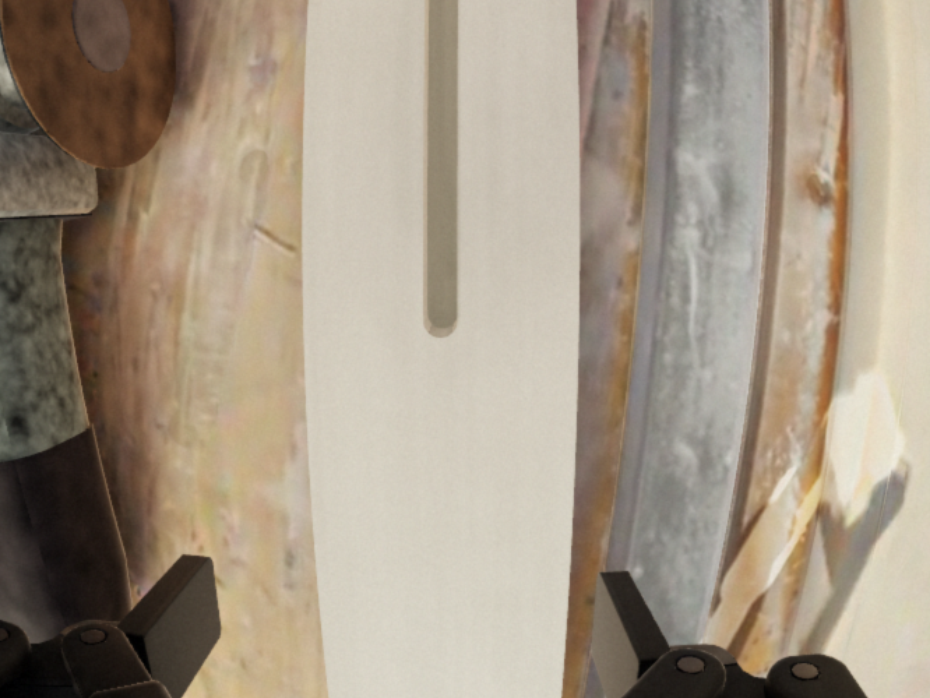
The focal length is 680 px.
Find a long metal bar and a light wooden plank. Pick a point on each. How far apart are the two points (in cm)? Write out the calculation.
Long metal bar: at (690, 25), depth ≈ 23.6 cm
Light wooden plank: at (427, 288), depth ≈ 22.5 cm
Difference across the image ≈ 14.1 cm
Depth difference = 23.6 − 22.5 = 1.1 cm
Total distance = √(difference across the image² + depth difference²) = √(14.1² + 1.1²) = 14.1 cm
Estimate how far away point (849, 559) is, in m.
0.228
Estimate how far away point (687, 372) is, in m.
0.248
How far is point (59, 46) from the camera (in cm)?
17.0
